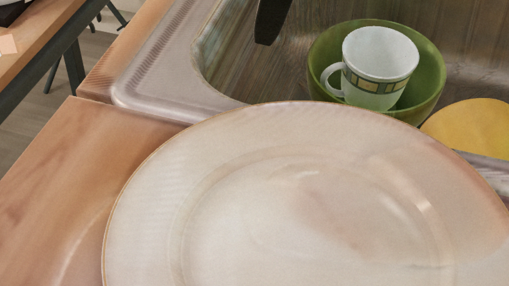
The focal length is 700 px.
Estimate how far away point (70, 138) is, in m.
0.558
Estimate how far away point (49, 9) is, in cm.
95.1
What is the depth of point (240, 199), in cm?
49.4
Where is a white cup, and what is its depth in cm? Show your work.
Pixel: (381, 62)
Edge pixels: (342, 50), (405, 85)
Apparent span = √((405 − 342)² + (85 − 50)²) = 72 px
Actual span ≈ 8.1 cm
Depth = focal length × actual span / apparent span = 700 × 8.1 / 72 = 78.8 cm
